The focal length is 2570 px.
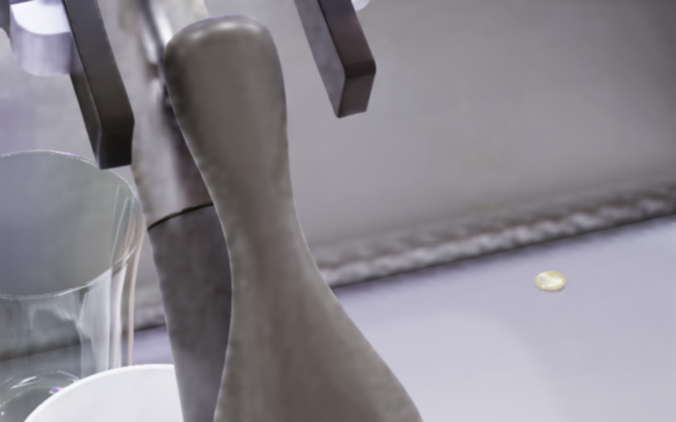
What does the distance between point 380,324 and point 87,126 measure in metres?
0.556

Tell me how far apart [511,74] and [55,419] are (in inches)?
10.66

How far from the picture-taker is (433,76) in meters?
1.109

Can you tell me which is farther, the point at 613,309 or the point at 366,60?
the point at 613,309

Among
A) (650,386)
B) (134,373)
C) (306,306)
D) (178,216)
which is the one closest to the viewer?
(306,306)

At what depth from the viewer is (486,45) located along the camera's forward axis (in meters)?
1.109

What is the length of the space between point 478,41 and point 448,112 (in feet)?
0.119

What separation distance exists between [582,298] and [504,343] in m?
0.046

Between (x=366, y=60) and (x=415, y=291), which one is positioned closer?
(x=366, y=60)

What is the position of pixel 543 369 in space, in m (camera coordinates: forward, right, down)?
(1.102, 0.088, 0.068)

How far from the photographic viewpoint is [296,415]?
0.550 metres

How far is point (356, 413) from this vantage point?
551 mm

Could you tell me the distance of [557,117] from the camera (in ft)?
3.752

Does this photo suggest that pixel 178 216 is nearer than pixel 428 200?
Yes

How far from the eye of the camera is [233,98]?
1.857 ft

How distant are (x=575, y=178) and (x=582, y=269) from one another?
0.146ft

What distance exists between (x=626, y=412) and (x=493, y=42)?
6.66 inches

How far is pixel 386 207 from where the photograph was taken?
3.741 ft

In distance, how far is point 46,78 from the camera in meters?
1.046

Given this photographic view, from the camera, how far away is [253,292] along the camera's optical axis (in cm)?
56.2

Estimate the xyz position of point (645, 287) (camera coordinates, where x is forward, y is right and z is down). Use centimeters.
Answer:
(114.0, 13.6, 3.4)

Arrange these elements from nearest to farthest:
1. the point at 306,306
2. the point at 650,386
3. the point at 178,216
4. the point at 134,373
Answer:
the point at 306,306 < the point at 178,216 < the point at 134,373 < the point at 650,386

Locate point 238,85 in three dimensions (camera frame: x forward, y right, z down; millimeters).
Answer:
(566, -22, -28)
